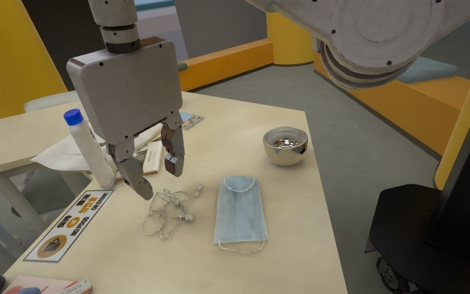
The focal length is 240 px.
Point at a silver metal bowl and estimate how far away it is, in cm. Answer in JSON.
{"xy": [278, 148], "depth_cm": 56.7}
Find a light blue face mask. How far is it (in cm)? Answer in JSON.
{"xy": [243, 196], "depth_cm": 52.6}
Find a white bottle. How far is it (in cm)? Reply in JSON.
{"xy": [81, 129], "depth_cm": 54.1}
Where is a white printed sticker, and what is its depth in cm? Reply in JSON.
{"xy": [91, 203], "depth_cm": 58.6}
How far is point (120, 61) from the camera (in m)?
0.330
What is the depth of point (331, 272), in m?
0.373
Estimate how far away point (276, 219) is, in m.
0.472
